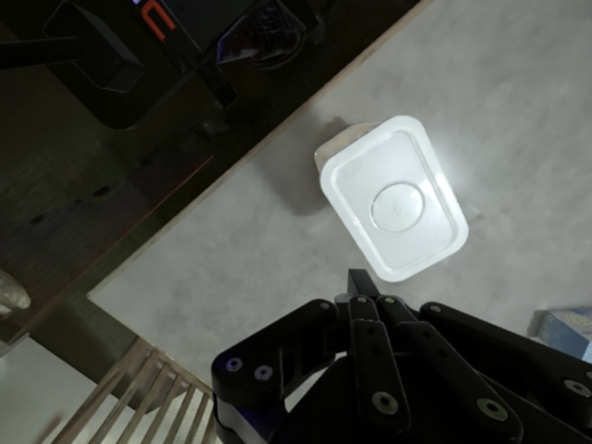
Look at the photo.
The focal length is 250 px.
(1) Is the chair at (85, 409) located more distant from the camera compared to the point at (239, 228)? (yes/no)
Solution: yes
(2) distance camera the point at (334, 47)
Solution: 98.3 cm
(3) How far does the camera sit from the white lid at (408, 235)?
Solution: 26.6 cm
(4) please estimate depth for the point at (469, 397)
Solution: 6.5 cm
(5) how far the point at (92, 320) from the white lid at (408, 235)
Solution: 178.7 cm
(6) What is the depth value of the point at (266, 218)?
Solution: 42.5 cm
